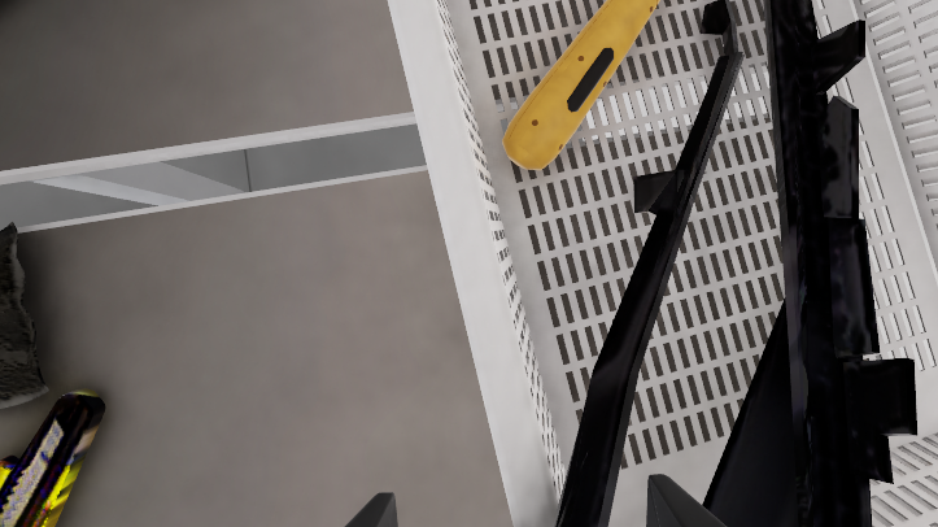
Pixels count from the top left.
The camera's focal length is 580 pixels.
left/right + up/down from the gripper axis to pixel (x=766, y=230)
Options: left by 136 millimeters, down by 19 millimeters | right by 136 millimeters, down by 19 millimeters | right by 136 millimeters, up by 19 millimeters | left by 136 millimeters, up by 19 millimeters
right by 136 millimeters, down by 19 millimeters
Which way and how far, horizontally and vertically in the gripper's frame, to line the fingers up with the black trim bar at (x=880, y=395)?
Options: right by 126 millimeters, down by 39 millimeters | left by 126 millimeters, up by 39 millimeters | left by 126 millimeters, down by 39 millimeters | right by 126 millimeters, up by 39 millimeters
right by 126 millimeters, down by 39 millimeters
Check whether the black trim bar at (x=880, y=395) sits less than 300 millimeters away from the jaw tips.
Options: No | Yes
Yes
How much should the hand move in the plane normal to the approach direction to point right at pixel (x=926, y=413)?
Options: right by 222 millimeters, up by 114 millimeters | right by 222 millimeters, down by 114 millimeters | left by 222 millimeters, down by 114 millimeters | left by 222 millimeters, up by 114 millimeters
right by 222 millimeters, down by 114 millimeters
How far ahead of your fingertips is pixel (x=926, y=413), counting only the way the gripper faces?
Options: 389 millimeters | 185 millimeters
185 millimeters
